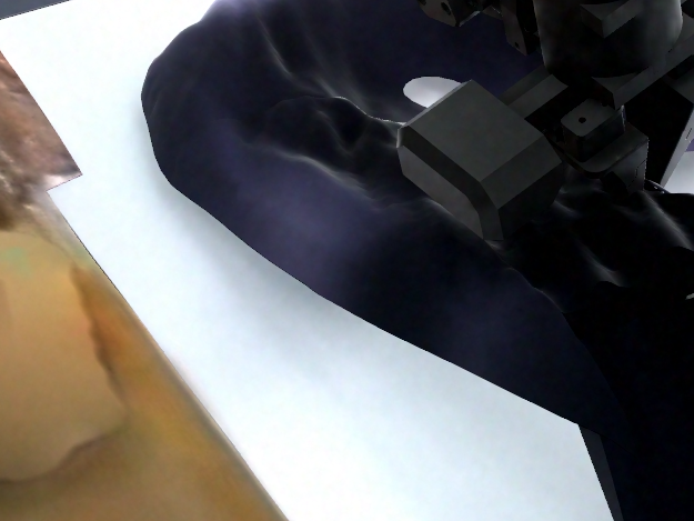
| camera range to point (231, 493) | 1.42m |
| camera depth of point (304, 259) | 1.47m |
| camera range to point (13, 463) | 1.42m |
| point (330, 4) observed depth | 1.63m |
| d(point (304, 259), point (330, 4)) | 0.20m |
| real distance point (354, 161) to point (13, 463) | 0.21m |
| point (587, 201) depth from viewpoint | 1.44m |
